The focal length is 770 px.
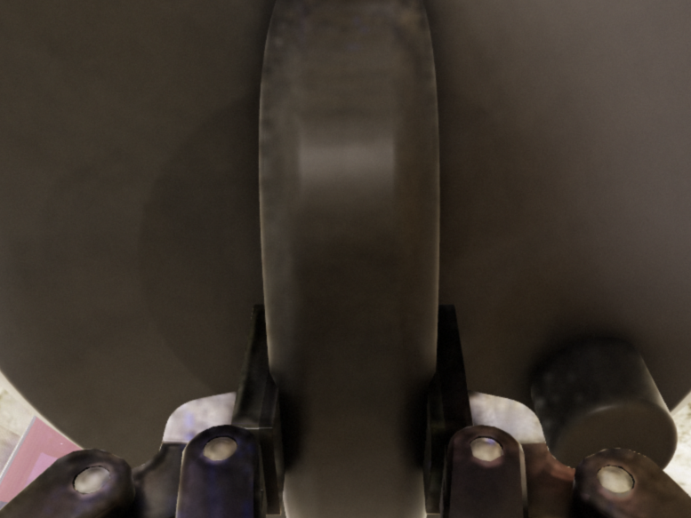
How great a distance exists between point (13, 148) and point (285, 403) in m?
0.087

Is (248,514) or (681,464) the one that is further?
(681,464)

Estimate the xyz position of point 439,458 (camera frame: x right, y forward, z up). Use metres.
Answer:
(0.016, 0.130, -0.033)

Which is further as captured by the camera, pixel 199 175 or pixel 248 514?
pixel 199 175

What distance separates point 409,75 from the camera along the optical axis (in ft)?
0.408

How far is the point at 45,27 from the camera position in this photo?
0.157m

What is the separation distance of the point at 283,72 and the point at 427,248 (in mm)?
37

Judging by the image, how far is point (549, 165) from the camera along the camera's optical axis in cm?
16.4

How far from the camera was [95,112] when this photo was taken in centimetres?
16.3

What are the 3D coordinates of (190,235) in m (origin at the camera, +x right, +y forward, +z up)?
(-0.035, 0.174, 0.005)

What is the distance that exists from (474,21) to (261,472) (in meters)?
0.094

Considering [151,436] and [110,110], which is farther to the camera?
[151,436]

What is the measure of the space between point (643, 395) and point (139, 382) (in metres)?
0.124

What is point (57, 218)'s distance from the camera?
0.580ft

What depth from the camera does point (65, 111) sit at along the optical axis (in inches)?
6.45

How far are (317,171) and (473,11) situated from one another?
0.054m

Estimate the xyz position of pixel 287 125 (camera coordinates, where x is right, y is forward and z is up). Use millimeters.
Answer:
(-9, 122, 21)

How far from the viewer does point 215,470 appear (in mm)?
116

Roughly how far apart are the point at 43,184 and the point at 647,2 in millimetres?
135

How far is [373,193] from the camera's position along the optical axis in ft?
0.399

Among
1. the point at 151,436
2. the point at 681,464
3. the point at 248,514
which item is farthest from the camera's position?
the point at 681,464

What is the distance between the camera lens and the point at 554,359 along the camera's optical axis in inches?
7.52

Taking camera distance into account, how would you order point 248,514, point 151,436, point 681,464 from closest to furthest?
point 248,514 < point 151,436 < point 681,464
